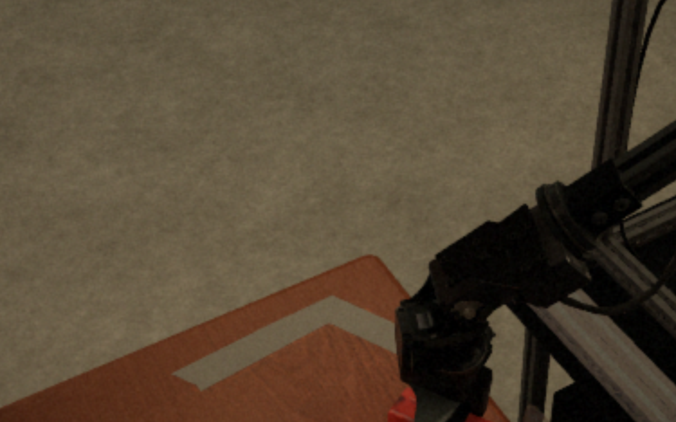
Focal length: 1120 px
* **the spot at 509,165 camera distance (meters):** 2.1
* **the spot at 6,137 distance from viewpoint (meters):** 2.3
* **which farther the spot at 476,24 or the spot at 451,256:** spot at 476,24
